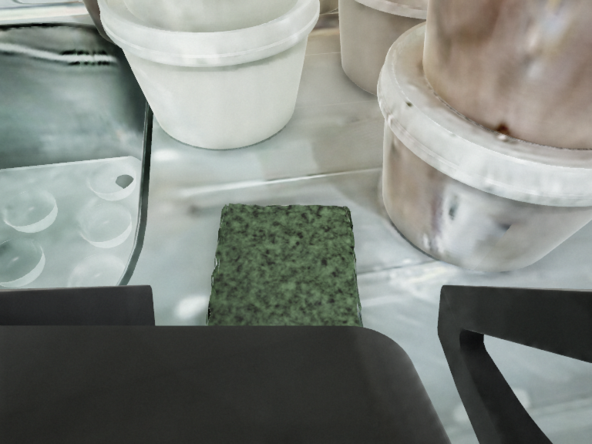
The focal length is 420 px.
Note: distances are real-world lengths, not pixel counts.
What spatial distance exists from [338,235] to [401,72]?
7.4cm

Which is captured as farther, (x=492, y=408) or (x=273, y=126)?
(x=273, y=126)

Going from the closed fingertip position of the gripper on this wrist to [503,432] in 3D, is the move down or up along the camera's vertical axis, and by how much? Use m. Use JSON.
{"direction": "down", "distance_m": 0.018}

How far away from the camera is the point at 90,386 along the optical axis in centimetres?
2.8

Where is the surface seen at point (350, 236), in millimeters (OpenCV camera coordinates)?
(24, 6, 186)

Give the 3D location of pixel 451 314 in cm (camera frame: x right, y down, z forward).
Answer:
(3.9, 2.3, 10.4)

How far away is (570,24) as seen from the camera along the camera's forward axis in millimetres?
111

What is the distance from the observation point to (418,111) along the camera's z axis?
0.153 m

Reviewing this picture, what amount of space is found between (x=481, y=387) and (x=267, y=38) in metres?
0.170

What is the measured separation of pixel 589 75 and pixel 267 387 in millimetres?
138

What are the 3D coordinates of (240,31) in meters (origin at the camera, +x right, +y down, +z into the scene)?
(-0.025, -0.086, 0.189)

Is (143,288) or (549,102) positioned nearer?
(143,288)

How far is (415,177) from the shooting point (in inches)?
6.84

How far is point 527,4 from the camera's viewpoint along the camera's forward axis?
0.114m

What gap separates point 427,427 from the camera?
0.023m

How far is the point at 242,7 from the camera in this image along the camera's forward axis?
0.188m

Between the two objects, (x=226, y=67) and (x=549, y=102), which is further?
(x=226, y=67)

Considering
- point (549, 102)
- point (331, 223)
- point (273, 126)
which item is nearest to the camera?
point (549, 102)

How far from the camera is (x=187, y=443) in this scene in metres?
0.022

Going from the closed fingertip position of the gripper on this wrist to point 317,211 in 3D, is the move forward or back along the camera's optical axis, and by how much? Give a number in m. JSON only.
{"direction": "forward", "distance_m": 0.081}

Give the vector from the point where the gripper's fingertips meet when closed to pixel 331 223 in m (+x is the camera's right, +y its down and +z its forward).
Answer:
(0.016, -0.023, 0.077)

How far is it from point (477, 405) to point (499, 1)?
0.109m

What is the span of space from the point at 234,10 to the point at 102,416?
0.195 m

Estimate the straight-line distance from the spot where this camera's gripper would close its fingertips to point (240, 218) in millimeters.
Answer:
86

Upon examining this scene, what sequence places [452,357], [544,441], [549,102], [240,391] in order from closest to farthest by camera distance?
[240,391] < [544,441] < [452,357] < [549,102]

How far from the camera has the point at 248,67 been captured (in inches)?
8.12

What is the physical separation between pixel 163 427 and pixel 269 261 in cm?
15.3
